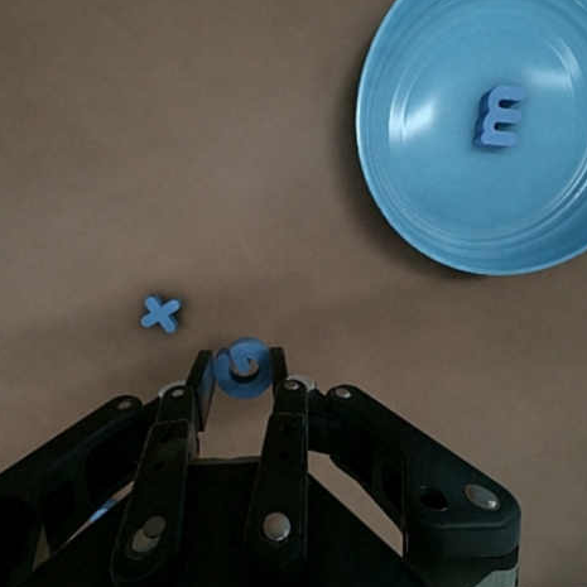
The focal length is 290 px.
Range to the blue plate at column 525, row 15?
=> Approx. 19.5 cm.
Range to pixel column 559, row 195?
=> Approx. 22.7 cm.
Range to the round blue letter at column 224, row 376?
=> Approx. 15.7 cm.
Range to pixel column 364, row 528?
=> Approx. 7.1 cm.
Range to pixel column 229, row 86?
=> Approx. 17.9 cm.
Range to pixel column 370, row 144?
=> Approx. 19.4 cm.
